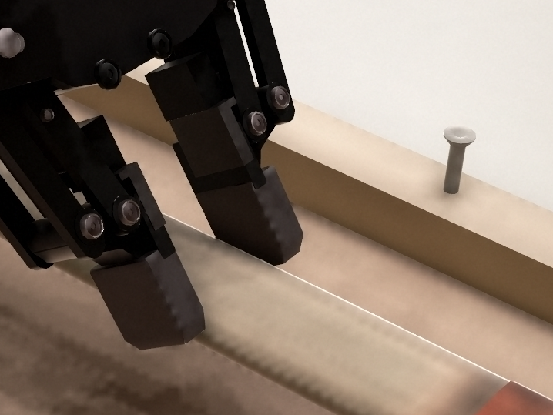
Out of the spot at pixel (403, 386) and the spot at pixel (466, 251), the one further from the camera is the spot at pixel (466, 251).
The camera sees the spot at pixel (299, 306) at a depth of 343 millimetres.
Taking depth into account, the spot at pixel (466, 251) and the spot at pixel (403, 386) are 77 millimetres apart.
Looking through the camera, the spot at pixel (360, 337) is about 337 millimetres away.
